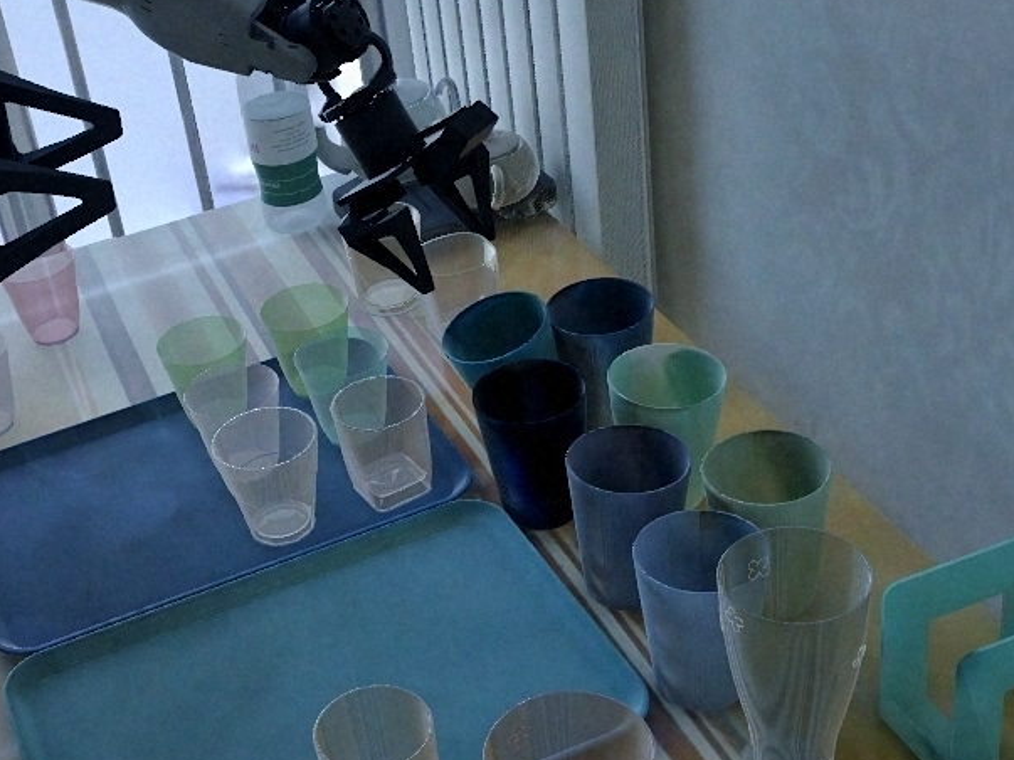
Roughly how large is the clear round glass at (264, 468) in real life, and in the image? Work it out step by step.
Real size: about 10.1 cm
Opposite edges: (264, 406), (264, 544)
Size in pixels = 544 - 406 = 138 px
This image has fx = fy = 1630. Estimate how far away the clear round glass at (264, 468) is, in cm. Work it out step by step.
Depth = focal length * real size / size in pixels = 1630 * 10.1 / 138 = 119.3 cm
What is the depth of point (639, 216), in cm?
148.0
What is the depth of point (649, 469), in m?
1.086
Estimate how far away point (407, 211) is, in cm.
129.2
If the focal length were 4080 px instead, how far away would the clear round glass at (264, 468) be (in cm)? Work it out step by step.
Depth = focal length * real size / size in pixels = 4080 * 10.1 / 138 = 298.6 cm
